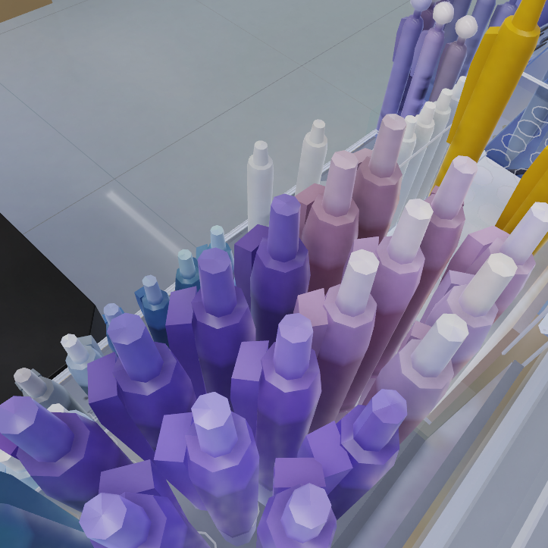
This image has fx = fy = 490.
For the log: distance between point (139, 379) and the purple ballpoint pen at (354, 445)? 3 centimetres
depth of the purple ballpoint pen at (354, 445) 7 centimetres
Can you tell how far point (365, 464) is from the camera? 7 centimetres
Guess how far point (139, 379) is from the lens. 8 centimetres
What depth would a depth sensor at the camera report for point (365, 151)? 11 centimetres
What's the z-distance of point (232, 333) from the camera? 9 centimetres
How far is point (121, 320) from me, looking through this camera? 7 centimetres
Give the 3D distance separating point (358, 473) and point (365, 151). 7 centimetres
